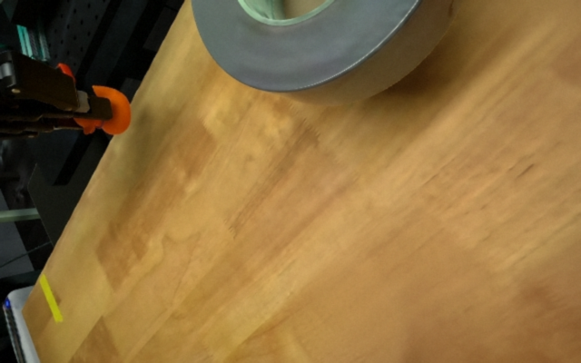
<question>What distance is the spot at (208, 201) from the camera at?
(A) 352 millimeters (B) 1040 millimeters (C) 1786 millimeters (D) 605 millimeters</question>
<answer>(A) 352 millimeters</answer>
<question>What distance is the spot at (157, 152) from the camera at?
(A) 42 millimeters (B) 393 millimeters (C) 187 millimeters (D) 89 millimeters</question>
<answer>(B) 393 millimeters</answer>
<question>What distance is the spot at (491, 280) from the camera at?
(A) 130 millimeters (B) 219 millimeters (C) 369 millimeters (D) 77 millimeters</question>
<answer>(B) 219 millimeters</answer>
